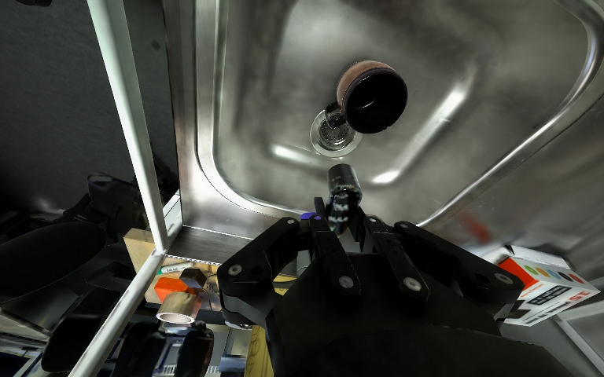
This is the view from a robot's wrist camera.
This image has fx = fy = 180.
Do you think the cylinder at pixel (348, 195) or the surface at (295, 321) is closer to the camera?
The surface at (295, 321)
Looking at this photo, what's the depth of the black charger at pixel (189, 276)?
45.1 cm
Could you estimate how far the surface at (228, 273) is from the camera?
7.7 cm
